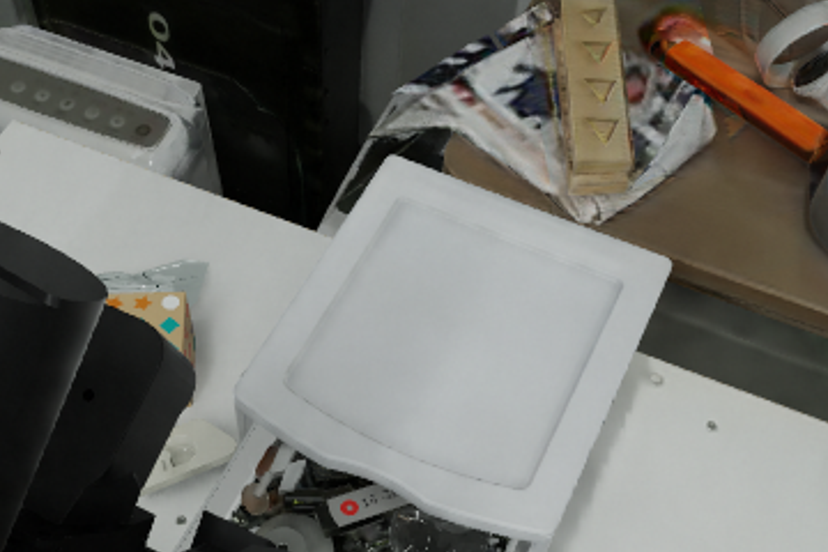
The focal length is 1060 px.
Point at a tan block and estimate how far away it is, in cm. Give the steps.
Position in the image: (599, 35)
Edge pixels: (559, 96), (627, 89)
Size in pixels = sqrt((627 - 559)^2 + (96 - 89)^2) = 68 px
Physical size: about 6.7 cm
Depth = focal length * physical size / size in pixels = 1060 * 6.7 / 68 = 104.4 cm
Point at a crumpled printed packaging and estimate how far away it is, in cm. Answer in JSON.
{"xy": [523, 139], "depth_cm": 98.3}
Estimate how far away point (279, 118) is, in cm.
160.6
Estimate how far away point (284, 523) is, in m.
0.568
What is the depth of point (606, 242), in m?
0.603
